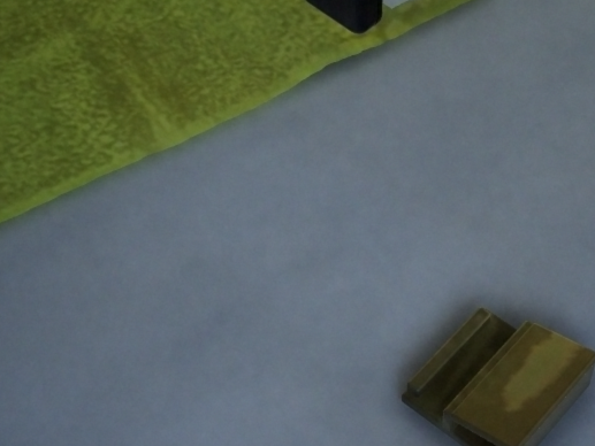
[request] Answer this for the image: the surface at (284, 138) closer to the camera than the metal block at (513, 371)? Return a boolean.
[reply] False
[request] Tell me how far it is between the metal block at (513, 371) and the surface at (419, 343).
[reply] That's roughly 3.8 centimetres.
[request] Checking: how far is the surface at (563, 422) from my camera right now?
[reply] Its depth is about 34.8 centimetres.
